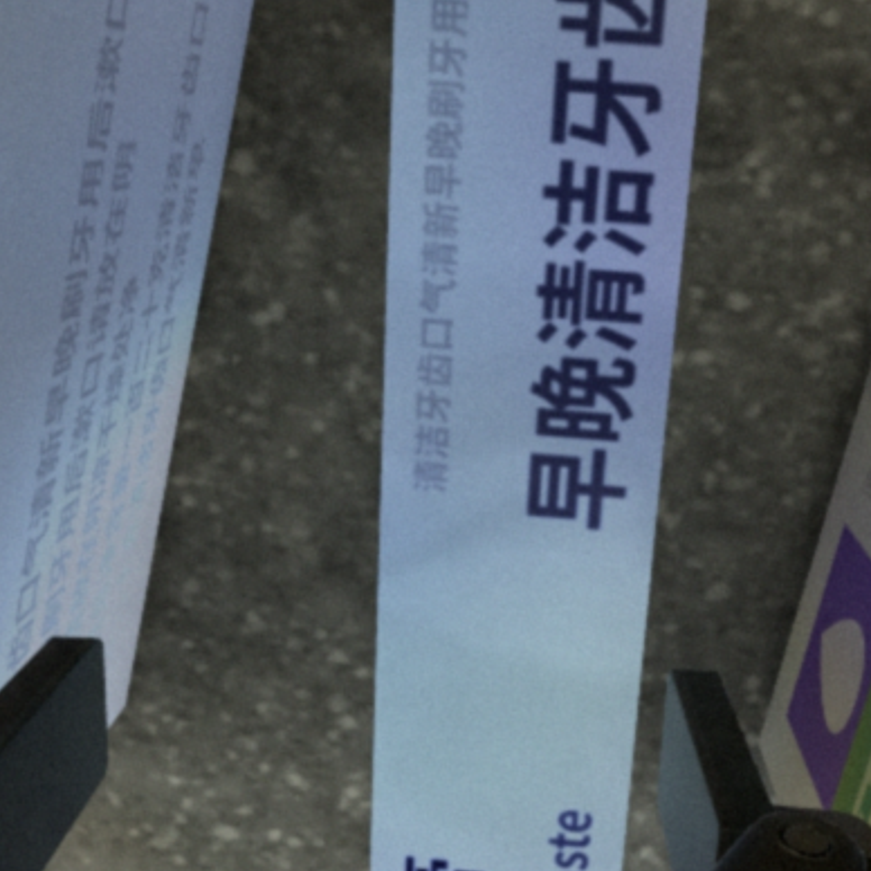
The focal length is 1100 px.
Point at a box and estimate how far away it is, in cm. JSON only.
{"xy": [542, 647], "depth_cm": 20.2}
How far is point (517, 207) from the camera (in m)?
0.182
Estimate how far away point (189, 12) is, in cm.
25.2
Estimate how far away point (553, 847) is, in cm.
21.3
